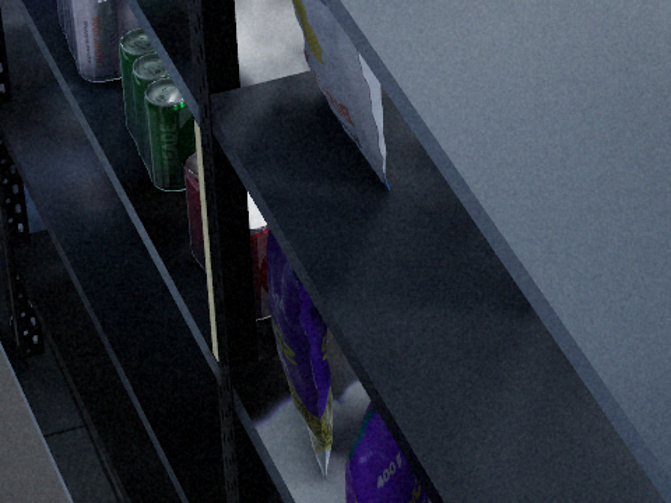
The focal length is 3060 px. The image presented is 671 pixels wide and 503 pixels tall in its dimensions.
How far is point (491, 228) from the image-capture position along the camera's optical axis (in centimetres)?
241.0

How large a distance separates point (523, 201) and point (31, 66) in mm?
2431

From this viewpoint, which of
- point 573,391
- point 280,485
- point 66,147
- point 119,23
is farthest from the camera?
point 66,147

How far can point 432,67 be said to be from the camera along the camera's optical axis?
2.568 metres

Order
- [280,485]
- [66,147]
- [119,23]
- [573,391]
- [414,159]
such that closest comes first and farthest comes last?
[573,391] → [414,159] → [280,485] → [119,23] → [66,147]

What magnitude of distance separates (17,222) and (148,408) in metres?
0.782

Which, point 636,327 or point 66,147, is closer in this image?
point 636,327

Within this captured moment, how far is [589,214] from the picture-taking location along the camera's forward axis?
94.65 inches

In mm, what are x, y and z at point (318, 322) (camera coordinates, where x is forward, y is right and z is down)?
(3210, -18, 74)

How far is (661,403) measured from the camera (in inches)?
87.68

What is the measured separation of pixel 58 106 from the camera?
4.601 meters

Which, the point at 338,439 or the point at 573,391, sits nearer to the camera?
the point at 573,391

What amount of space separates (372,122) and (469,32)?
45.2 centimetres

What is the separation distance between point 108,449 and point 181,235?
0.756 meters

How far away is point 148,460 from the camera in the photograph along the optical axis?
4385mm

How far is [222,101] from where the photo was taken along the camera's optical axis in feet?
10.610

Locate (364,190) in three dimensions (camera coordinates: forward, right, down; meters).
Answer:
(3.103, 0.029, -0.062)

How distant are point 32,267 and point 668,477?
2.674 meters

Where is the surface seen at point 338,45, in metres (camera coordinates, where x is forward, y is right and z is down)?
(2.986, 0.003, -0.201)

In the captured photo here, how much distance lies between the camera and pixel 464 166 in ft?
8.066

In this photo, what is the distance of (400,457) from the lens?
3.009 metres

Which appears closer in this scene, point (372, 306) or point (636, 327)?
point (636, 327)

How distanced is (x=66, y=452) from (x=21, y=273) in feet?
0.938
